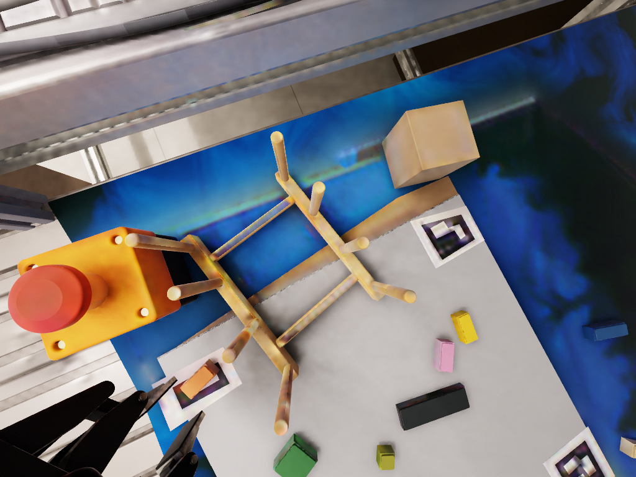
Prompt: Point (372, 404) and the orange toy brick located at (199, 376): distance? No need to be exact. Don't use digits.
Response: seven inches

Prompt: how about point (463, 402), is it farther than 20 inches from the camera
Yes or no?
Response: no

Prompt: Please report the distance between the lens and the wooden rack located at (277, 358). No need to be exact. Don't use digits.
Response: eight inches

